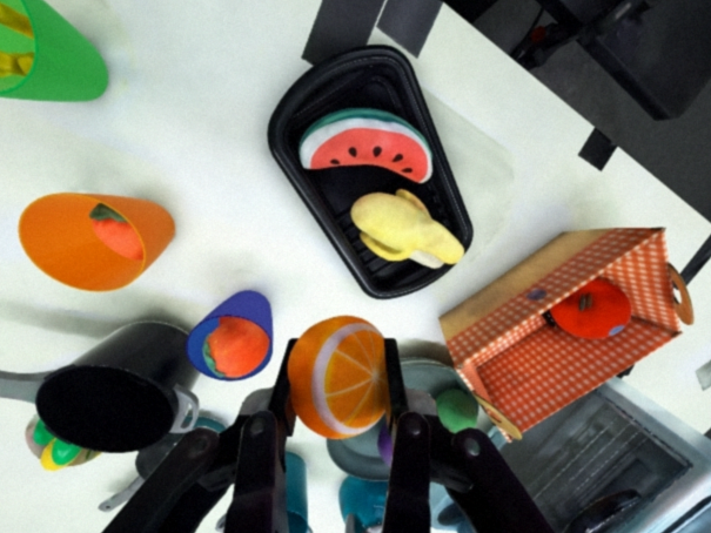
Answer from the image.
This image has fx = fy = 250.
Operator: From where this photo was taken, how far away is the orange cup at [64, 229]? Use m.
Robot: approx. 0.21 m
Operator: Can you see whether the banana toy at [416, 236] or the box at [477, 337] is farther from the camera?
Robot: the box
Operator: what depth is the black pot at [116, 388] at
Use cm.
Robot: approx. 30 cm
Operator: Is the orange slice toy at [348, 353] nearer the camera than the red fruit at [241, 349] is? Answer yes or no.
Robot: yes
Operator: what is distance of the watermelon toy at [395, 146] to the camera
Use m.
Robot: approx. 0.22 m
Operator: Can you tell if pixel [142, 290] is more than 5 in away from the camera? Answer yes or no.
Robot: yes
